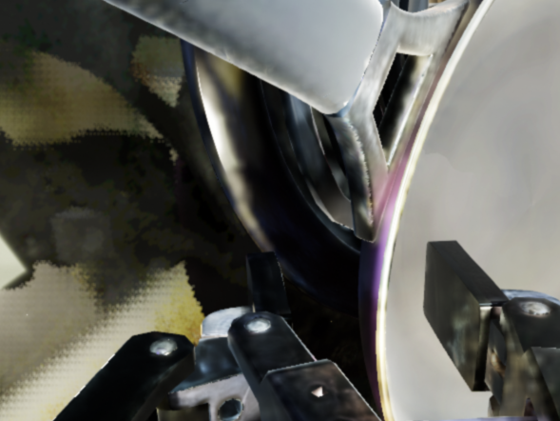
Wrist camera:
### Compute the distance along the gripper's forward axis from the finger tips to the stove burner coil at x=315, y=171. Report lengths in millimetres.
22

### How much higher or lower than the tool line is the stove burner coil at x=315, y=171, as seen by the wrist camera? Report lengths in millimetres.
24 up

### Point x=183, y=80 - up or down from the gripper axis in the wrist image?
up

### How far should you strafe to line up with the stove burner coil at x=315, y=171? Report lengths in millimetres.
6 to the left

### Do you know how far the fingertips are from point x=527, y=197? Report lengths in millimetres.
98

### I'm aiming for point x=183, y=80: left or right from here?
left

